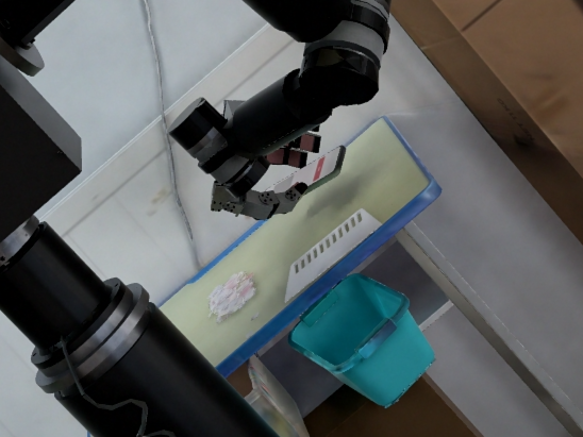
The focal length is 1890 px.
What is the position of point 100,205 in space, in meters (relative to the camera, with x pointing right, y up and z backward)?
(-0.312, 0.021, -3.077)

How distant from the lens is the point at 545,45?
111.51 inches

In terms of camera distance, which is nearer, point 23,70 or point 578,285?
point 23,70

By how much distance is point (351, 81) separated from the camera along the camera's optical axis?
231.7cm

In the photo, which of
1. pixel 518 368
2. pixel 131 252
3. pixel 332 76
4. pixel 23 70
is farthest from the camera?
pixel 131 252

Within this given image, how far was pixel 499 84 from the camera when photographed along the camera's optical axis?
2860 mm

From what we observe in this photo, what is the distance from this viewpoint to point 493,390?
324.2cm

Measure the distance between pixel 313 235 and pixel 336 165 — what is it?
0.113 metres

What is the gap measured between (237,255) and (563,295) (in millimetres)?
575

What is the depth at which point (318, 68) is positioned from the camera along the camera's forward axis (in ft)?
7.552

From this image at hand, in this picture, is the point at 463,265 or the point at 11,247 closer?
the point at 11,247

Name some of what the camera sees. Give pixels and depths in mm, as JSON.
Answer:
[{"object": "white slotted panel", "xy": [293, 284], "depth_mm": 2738}, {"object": "teal plastic bin", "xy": [370, 355], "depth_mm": 2591}]

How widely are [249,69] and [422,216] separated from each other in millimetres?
385

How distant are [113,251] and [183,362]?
824 mm

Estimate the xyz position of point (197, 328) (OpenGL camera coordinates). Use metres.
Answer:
(-0.145, -0.169, -2.904)

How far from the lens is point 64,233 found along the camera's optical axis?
10.115 feet

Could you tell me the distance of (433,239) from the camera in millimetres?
3157

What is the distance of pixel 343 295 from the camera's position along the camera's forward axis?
9.107 ft
